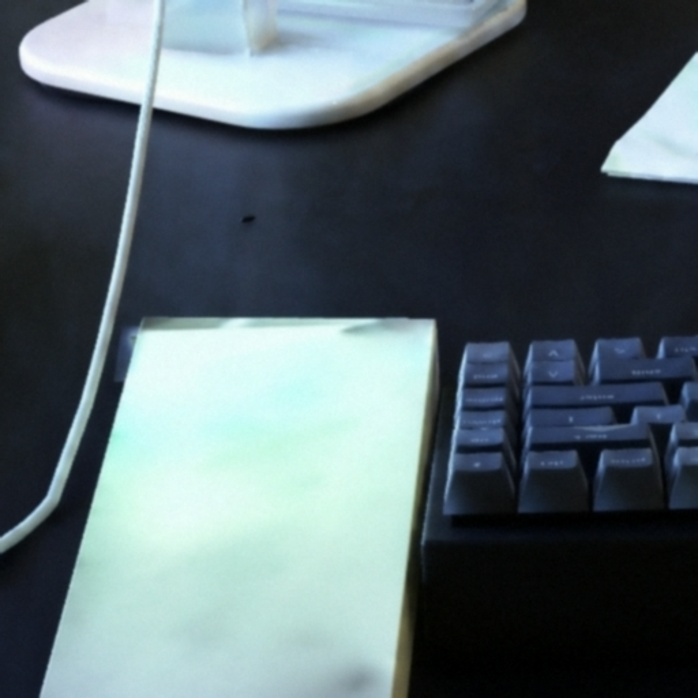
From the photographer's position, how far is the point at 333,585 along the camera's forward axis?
0.634m

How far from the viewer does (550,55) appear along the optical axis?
1.028m

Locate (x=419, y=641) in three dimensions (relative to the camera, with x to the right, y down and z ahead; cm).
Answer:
(1.8, 7.6, 65.4)

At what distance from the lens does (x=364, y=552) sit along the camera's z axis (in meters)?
0.647

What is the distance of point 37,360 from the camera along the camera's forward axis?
81.3 centimetres

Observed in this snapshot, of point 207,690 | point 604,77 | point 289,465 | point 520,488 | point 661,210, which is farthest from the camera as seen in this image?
point 604,77

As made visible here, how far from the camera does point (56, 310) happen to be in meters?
0.845

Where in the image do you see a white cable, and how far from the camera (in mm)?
(104, 336), 766 mm

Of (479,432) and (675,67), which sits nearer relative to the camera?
(479,432)

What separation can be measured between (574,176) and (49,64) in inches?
9.29

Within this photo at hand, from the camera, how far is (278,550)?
651 millimetres

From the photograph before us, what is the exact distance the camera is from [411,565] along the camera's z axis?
0.651m

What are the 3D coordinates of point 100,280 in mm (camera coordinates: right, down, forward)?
(-85, -24, 864)

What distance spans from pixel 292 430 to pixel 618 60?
36.2 cm

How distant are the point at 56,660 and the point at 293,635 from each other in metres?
0.058

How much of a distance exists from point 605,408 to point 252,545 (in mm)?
104

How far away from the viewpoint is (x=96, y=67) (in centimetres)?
101.5

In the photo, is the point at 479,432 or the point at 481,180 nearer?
the point at 479,432
